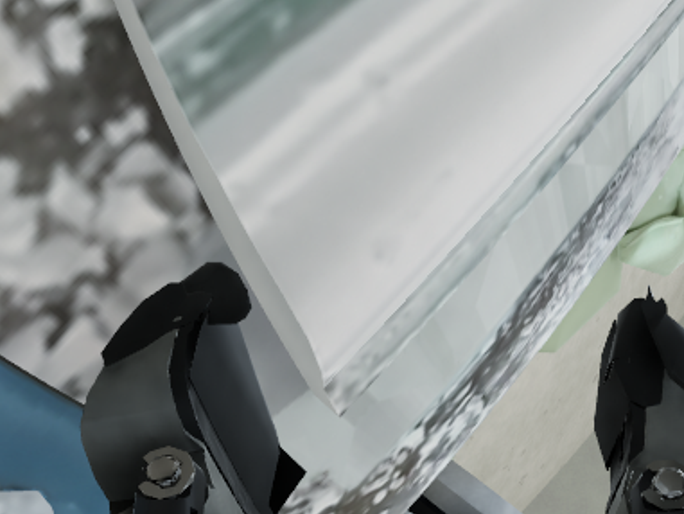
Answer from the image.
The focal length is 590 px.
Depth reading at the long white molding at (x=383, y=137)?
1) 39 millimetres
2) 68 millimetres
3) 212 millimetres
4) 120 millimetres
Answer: 4
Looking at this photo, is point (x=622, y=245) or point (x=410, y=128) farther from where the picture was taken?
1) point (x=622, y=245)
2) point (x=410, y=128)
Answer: 1
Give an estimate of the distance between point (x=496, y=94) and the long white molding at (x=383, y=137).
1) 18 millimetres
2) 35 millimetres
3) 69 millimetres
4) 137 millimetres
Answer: 2
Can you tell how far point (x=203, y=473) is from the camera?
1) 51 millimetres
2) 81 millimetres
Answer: 2
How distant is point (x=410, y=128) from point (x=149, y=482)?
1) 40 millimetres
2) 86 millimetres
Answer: 2
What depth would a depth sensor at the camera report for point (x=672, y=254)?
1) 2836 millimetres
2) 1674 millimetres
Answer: 2
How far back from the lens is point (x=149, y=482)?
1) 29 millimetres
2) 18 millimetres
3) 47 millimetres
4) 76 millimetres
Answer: 4
